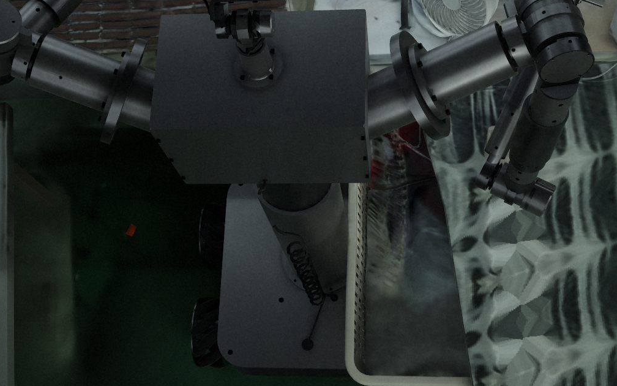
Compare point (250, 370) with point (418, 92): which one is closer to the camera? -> point (418, 92)
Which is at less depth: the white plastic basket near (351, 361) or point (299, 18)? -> point (299, 18)
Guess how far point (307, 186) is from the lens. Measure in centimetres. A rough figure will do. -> 144
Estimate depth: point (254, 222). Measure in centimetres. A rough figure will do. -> 212
